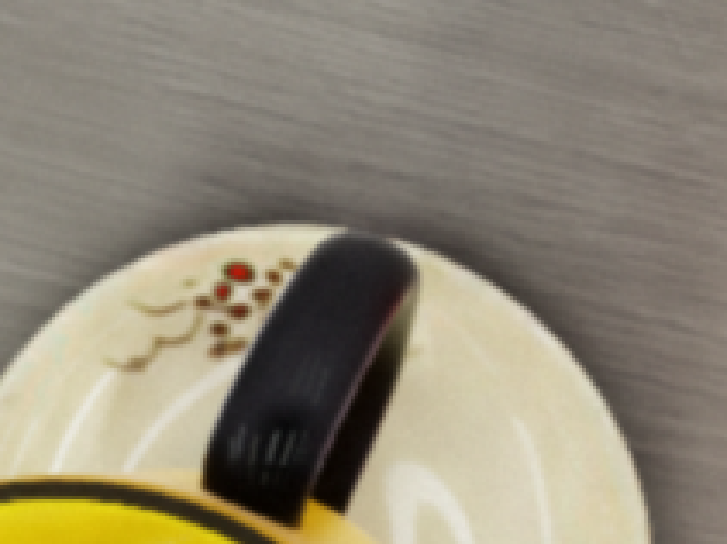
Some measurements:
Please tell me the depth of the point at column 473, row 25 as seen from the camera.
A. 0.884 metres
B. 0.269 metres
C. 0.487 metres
B.

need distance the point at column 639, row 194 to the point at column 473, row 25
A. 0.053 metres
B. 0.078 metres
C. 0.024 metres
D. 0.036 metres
A.

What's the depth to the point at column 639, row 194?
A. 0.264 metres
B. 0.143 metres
A.

